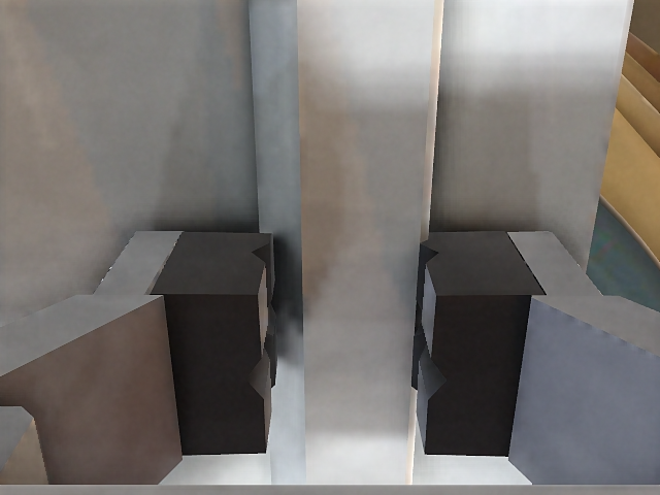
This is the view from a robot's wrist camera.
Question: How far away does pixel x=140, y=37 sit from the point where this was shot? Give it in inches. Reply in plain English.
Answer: The distance from the camera to pixel x=140, y=37 is 2.6 inches.

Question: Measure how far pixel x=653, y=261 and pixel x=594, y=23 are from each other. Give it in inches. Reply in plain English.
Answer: The actual distance between pixel x=653, y=261 and pixel x=594, y=23 is close to 5.4 inches.

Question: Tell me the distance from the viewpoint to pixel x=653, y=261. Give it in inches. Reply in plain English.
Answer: From where the picture was taken, pixel x=653, y=261 is about 7.2 inches away.

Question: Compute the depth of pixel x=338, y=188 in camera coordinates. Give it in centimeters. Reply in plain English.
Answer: From the lens, pixel x=338, y=188 is about 6.5 centimeters away.

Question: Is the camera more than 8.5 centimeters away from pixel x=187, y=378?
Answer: no

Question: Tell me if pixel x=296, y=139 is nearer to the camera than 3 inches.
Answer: yes

